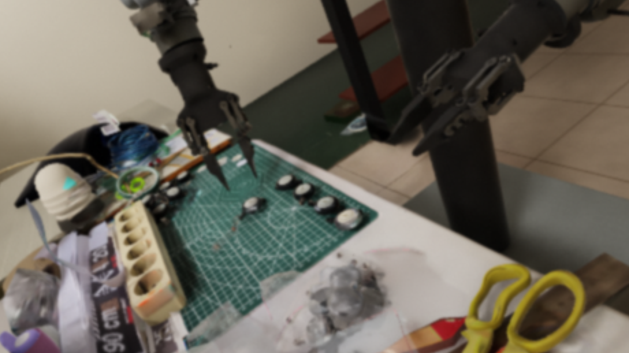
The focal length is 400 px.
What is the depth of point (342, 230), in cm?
46.8
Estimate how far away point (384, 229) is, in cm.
45.5
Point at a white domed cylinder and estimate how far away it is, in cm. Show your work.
Location: (71, 199)
Endpoints: (42, 168), (88, 223)
Size in pixels = sqrt((88 - 42)^2 + (223 - 168)^2) = 72 px
Actual size ≈ 12.7 cm
Distance = focal length * actual size / size in pixels = 400 * 12.7 / 72 = 70.6 cm
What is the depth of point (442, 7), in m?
0.678
